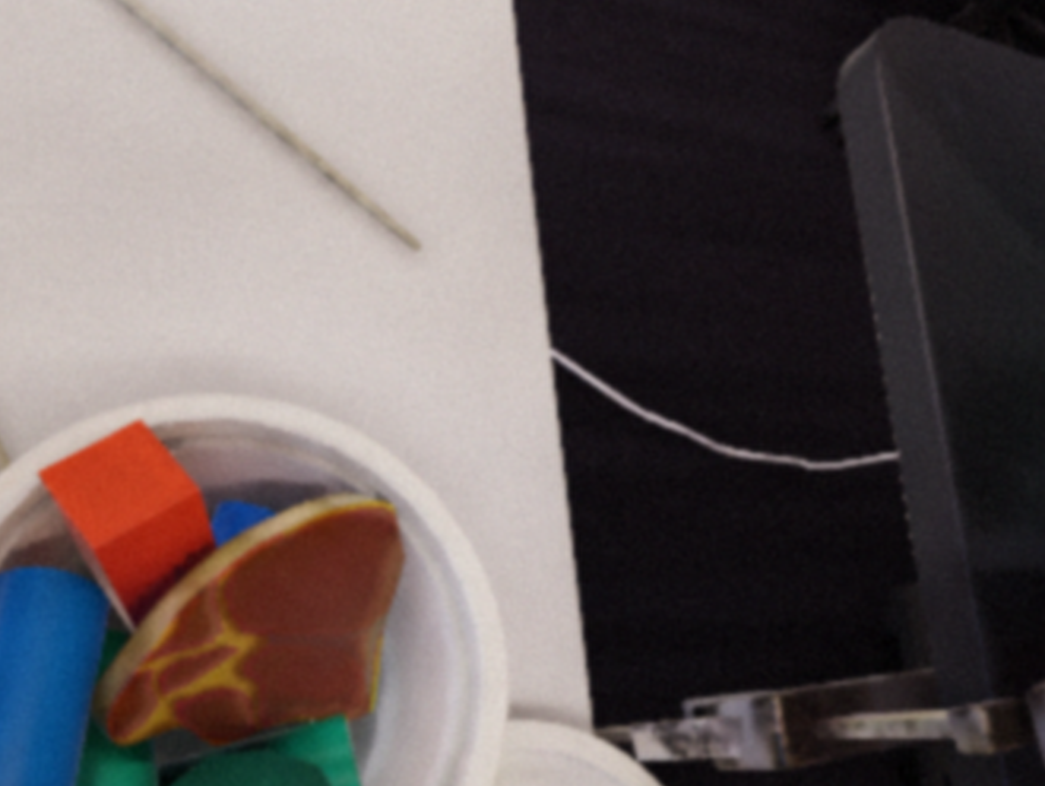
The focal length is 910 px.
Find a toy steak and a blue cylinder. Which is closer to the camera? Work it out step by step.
Toy steak: pixel (223, 648), depth ≈ 23.7 cm
Blue cylinder: pixel (14, 781), depth ≈ 19.3 cm
Comparison: 19.3 < 23.7
Closer: blue cylinder
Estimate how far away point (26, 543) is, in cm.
23.8
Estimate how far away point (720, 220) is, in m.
1.447
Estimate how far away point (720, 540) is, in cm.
130.0
